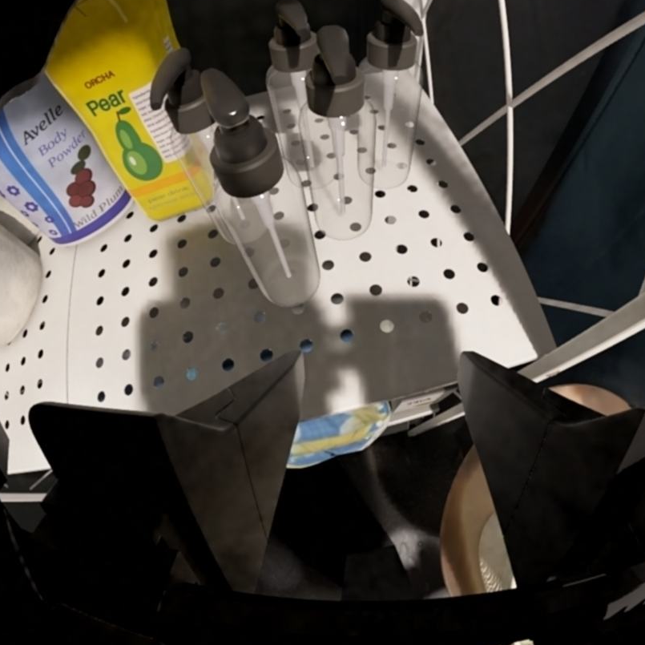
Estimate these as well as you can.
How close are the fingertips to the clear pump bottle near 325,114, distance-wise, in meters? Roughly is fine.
Approx. 0.12m.
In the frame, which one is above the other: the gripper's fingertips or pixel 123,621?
The gripper's fingertips.
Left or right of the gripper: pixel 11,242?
Left.
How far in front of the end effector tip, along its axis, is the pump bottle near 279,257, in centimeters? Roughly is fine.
Approx. 7cm.
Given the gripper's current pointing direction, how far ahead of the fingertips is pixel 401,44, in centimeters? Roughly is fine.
Approx. 10cm.
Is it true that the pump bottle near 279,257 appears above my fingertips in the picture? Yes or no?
Yes.
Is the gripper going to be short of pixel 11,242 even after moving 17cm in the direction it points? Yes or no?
No.
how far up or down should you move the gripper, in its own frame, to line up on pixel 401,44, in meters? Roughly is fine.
0.13m up.
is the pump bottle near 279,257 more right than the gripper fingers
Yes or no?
No.
